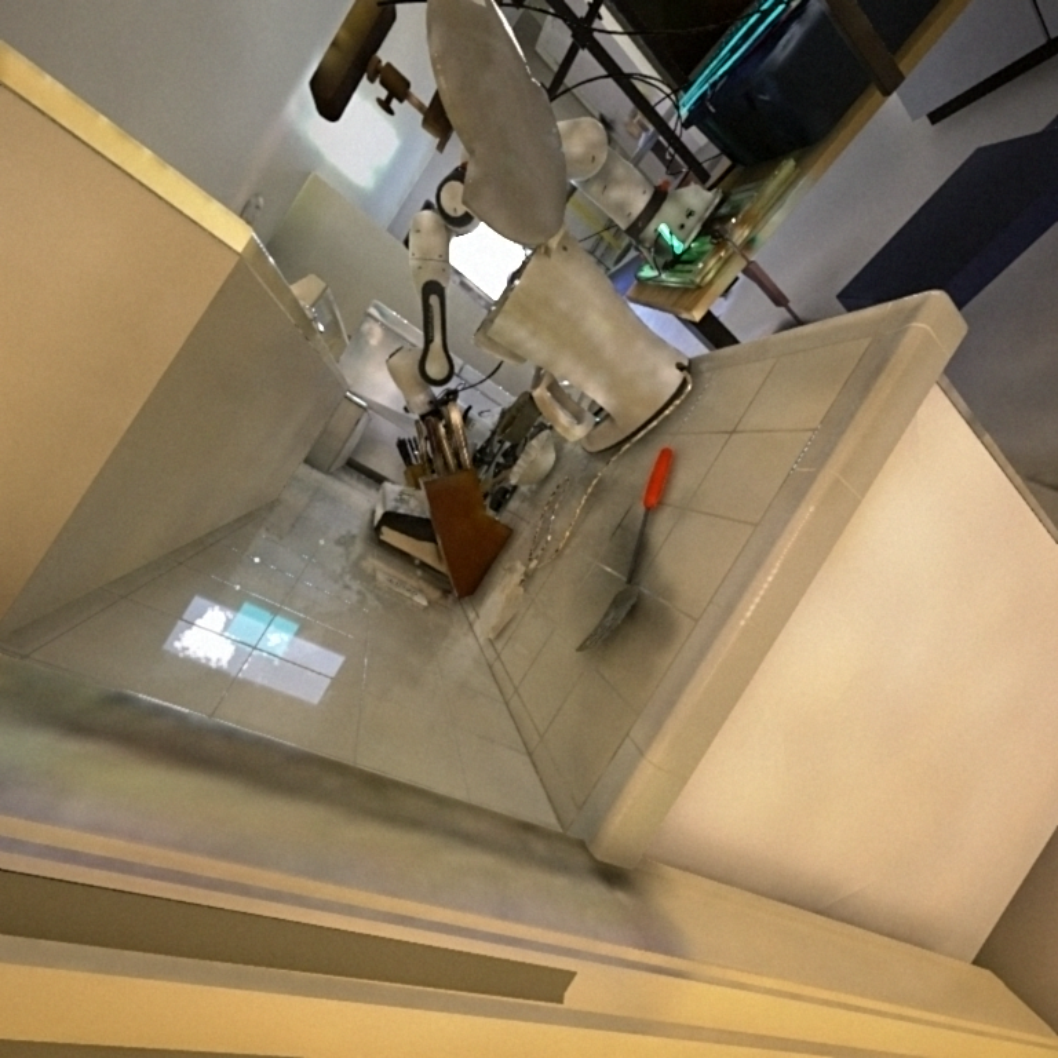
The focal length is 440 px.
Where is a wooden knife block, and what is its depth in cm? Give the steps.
Position in the image: (473, 558)
Edges: (436, 539), (497, 519)
Span in the image = sqrt((497 - 436)^2 + (539 - 519)^2) = 64 px
Physical span: about 13.9 cm
Depth = focal length * physical span / span in the image = 440 * 13.9 / 64 = 95.6 cm
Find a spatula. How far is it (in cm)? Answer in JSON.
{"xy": [619, 601], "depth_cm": 54.7}
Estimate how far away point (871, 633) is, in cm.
50.8
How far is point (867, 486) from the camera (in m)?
0.409
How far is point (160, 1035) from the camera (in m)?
0.212
